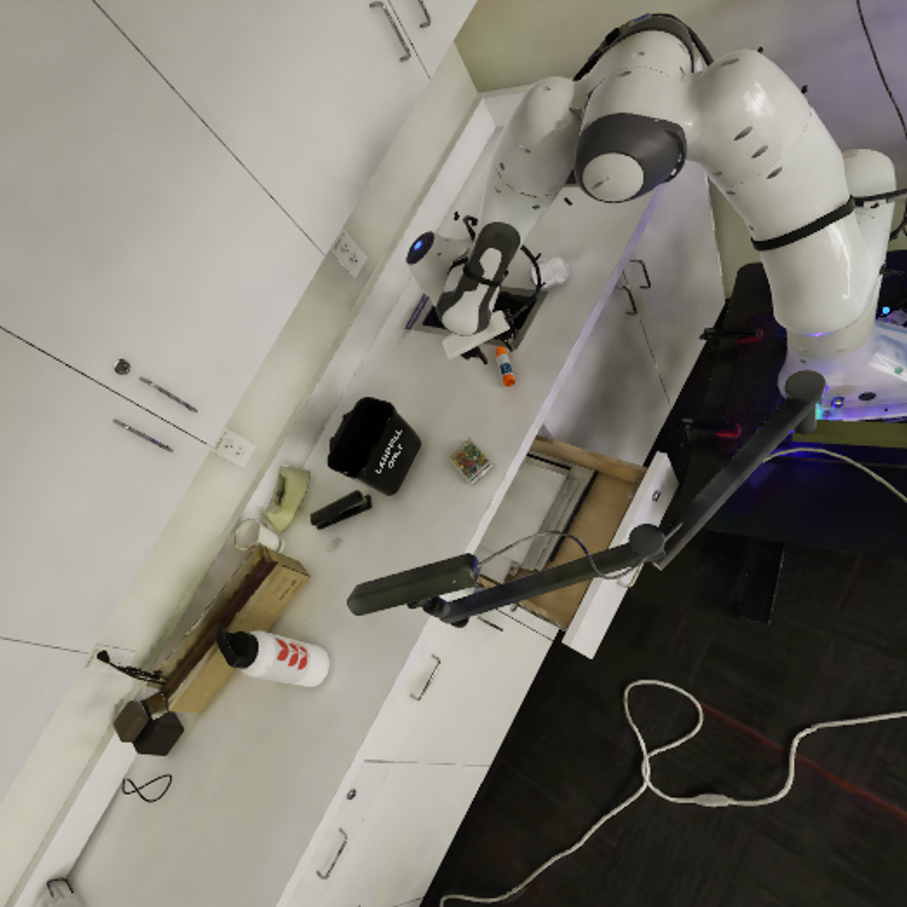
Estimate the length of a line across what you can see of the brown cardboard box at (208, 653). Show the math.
Physical size ~ 49.0 cm
Endpoints: (158, 717), (287, 557)
Apparent size = sqrt((287 - 158)**2 + (717 - 557)**2) = 206 px
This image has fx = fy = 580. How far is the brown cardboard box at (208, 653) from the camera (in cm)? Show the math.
Distance = focal length * physical size / apparent size = 580 * 49.0 / 206 = 138.0 cm
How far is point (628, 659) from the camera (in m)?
1.790
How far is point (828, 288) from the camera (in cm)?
70.1
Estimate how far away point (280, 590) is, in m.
1.407
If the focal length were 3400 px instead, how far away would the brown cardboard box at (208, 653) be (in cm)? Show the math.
Distance = focal length * physical size / apparent size = 3400 * 49.0 / 206 = 808.7 cm
